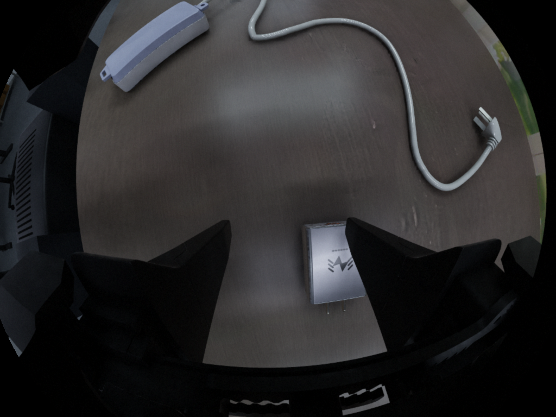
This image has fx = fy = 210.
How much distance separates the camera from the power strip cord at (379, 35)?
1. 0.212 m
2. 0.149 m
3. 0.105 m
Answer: 2
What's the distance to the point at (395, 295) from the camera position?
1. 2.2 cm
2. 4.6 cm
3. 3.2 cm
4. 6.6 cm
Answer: 4
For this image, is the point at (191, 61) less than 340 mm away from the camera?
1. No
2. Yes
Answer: 2
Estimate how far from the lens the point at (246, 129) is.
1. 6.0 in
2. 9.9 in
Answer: 1
